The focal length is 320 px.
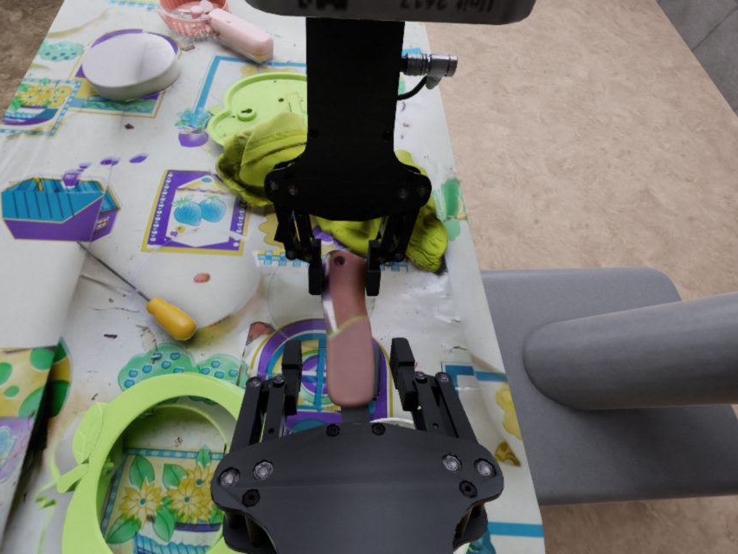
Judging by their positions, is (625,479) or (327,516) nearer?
(327,516)

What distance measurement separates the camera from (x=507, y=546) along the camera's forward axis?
0.273m

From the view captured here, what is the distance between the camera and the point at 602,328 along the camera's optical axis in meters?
0.626

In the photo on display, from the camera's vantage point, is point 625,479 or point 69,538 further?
point 625,479

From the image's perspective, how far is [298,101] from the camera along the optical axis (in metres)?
0.440

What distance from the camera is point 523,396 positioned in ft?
2.176

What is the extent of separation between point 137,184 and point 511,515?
1.741ft

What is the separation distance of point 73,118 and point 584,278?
39.72 inches

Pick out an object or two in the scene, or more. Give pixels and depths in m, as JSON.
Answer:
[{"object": "pink handled knife", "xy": [349, 317], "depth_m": 0.203}, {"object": "white round container", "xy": [115, 59], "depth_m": 0.431}, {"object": "orange handled screwdriver", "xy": [156, 306], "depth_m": 0.311}]

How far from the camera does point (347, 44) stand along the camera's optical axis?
0.459 feet

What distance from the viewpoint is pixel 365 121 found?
0.511 feet

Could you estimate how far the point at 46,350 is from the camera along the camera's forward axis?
0.990ft

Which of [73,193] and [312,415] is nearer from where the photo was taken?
[312,415]

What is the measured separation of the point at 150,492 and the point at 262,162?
0.335m

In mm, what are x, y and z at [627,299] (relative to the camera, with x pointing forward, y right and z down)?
(778, 582, 52)

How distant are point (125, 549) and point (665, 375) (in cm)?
74.1

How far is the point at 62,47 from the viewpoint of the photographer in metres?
0.460

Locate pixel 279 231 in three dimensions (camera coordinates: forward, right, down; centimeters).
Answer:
(18.5, -5.4, -2.7)
